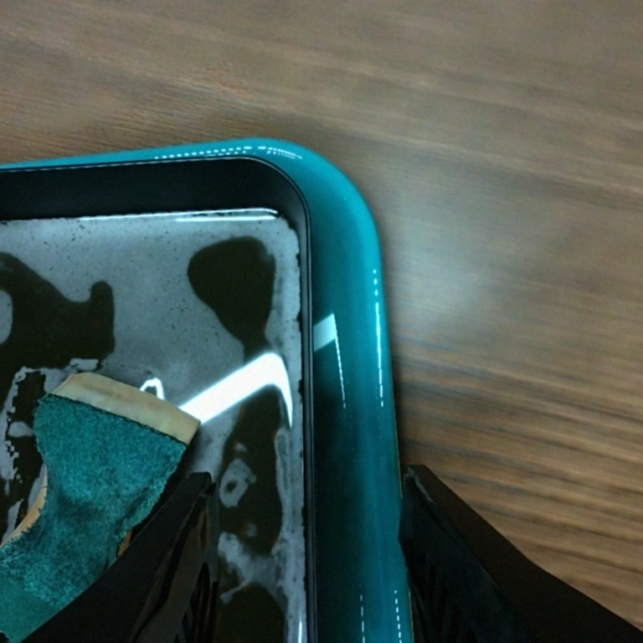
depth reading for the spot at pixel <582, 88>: 210 millimetres
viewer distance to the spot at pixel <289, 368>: 202 millimetres
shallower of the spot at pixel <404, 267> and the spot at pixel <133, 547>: the spot at pixel <133, 547>
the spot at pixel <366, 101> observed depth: 217 millimetres
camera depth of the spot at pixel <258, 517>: 199 millimetres
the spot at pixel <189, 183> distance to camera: 187 millimetres
